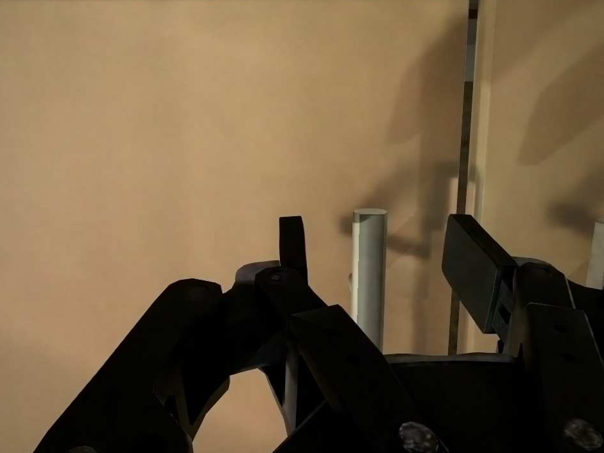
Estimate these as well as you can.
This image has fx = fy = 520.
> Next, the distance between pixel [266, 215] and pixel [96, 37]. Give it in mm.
around 90 mm
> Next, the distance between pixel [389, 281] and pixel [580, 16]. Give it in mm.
around 118 mm
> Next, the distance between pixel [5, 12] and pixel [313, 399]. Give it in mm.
around 175 mm
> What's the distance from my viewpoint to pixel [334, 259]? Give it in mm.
around 207 mm
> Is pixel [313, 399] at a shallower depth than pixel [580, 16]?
yes
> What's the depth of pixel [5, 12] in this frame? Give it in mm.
around 185 mm
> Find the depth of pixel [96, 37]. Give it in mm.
around 188 mm
